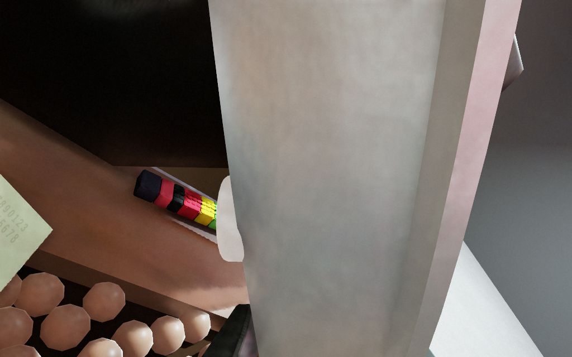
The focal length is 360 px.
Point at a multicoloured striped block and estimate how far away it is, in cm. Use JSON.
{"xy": [147, 192], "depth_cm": 23.9}
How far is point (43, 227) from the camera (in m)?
0.180
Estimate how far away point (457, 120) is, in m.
0.036
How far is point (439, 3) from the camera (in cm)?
3.5
